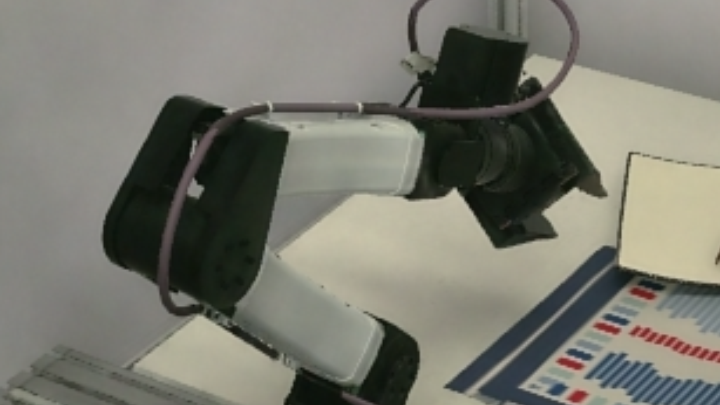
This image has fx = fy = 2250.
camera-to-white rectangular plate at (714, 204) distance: 7 feet
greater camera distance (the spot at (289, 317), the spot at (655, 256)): the spot at (655, 256)
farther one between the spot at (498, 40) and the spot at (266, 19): the spot at (266, 19)
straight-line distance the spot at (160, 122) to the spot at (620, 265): 2 feet
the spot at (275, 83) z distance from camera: 7 feet
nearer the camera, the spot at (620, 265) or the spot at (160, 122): the spot at (160, 122)
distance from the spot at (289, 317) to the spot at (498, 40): 1 foot
